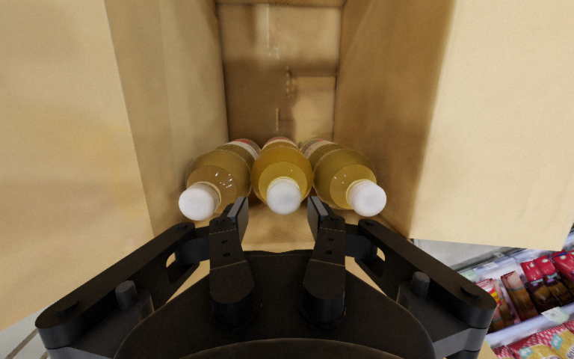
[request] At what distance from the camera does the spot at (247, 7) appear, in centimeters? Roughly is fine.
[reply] Approx. 35 cm.
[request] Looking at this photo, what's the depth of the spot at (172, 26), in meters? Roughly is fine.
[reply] Approx. 0.20 m.
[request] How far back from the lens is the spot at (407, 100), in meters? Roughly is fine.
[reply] Approx. 0.18 m.
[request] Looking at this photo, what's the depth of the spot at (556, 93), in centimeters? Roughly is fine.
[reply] Approx. 14 cm.
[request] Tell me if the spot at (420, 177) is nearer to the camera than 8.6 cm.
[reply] No.
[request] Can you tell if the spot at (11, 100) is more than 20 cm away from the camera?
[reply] No.
